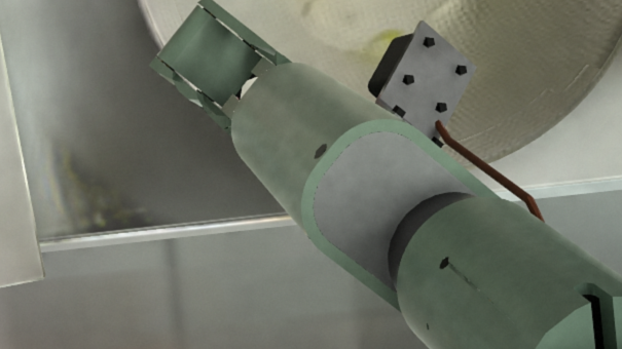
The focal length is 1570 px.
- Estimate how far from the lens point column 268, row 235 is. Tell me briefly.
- The depth of point column 268, row 235 is 1.55 metres.
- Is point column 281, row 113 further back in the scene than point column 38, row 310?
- No
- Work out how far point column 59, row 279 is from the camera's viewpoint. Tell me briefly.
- The range from the camera to point column 59, row 279 is 1.55 metres.
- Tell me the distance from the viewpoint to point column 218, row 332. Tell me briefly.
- In this image, the depth of point column 218, row 332 is roughly 1.54 metres.
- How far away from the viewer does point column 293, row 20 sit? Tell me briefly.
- The camera is separated from point column 293, row 20 by 0.77 metres.
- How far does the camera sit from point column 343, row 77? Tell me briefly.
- Along the camera's viewing axis, point column 343, row 77 is 0.76 metres out.
